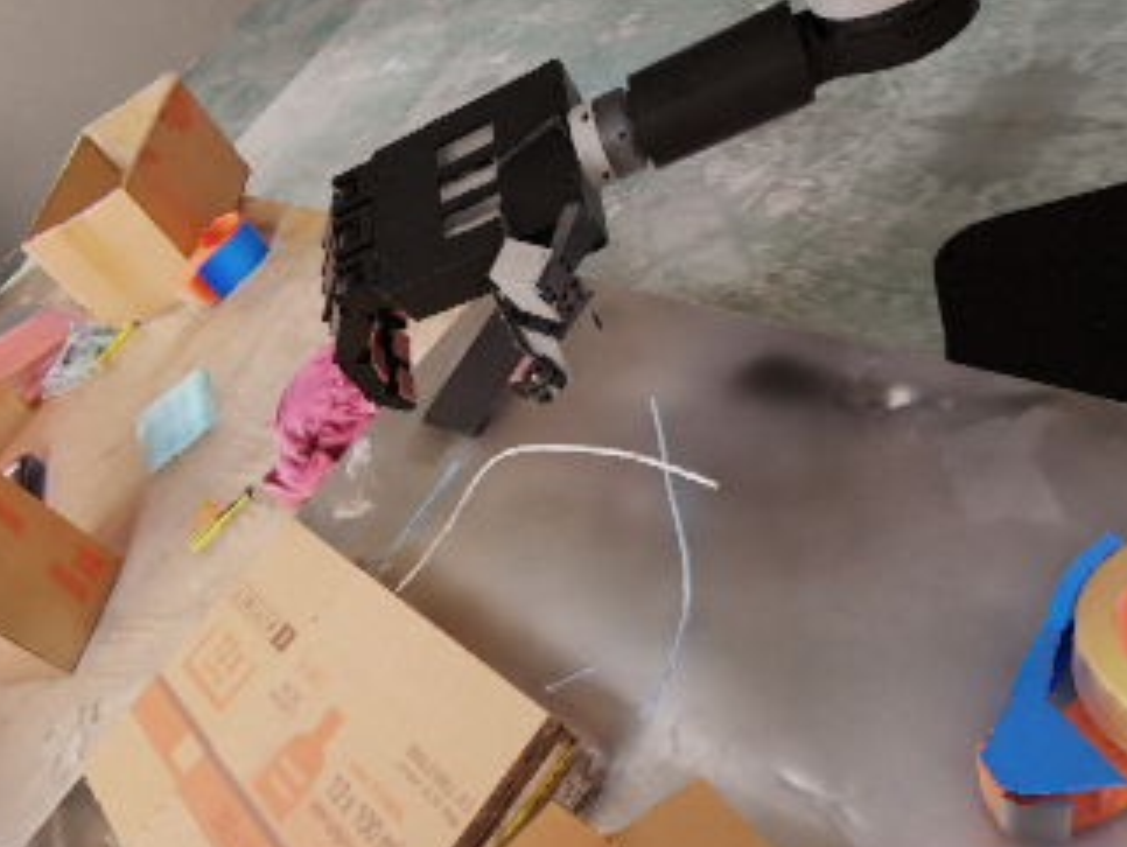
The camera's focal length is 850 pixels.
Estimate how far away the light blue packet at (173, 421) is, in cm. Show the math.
Actual span ≈ 12.0 cm
Edges: (141, 447), (209, 393)
Span in pixels = √((209 − 141)² + (447 − 393)²) = 87 px
Distance from the camera = focal length × actual span / span in pixels = 850 × 12.0 / 87 = 117.2 cm
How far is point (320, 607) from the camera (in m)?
0.620
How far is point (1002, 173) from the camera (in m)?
1.619
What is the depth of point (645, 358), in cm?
73.0
